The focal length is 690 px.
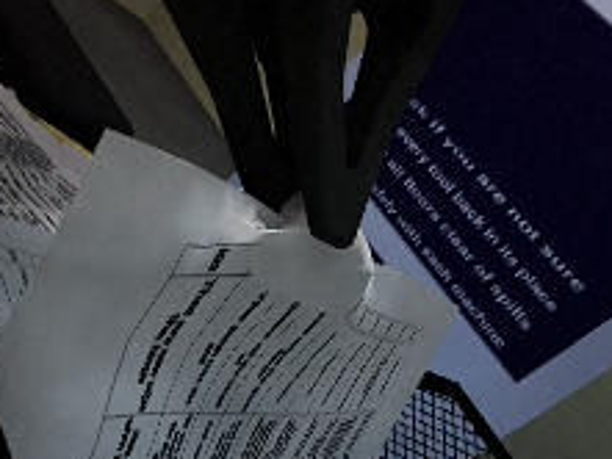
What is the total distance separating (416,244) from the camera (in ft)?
4.790

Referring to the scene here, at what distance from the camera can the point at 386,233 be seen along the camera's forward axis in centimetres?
149.2

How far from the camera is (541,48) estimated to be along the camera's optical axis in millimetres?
1433

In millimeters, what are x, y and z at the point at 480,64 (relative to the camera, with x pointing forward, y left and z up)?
(1477, -336, 320)

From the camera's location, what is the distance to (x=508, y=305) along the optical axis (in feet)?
4.469

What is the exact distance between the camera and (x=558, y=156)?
4.526ft

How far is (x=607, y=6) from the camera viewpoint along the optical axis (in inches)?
54.98

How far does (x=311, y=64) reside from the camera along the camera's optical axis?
134mm

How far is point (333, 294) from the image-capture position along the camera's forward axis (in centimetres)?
16.0

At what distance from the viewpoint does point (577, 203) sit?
4.425 ft
